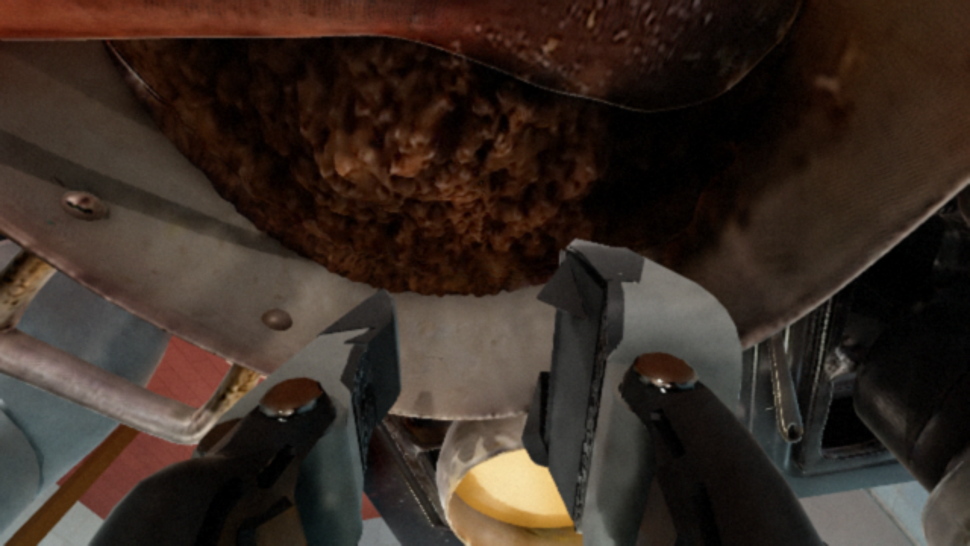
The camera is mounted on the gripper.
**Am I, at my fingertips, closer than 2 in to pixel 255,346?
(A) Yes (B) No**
B

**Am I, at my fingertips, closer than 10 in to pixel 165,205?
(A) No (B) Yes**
B

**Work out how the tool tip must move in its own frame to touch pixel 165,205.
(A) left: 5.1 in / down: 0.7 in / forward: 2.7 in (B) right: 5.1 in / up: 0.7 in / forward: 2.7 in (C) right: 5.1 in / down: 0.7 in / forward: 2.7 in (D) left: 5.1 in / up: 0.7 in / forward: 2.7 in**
D

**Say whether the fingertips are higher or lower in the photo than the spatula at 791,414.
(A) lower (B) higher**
B

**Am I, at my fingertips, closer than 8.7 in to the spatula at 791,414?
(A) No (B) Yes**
A

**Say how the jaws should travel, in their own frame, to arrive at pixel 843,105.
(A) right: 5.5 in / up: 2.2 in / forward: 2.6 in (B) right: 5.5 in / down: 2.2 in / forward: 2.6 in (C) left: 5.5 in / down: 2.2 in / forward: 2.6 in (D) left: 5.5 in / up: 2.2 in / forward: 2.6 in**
A

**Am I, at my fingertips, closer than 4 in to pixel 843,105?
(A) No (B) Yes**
A

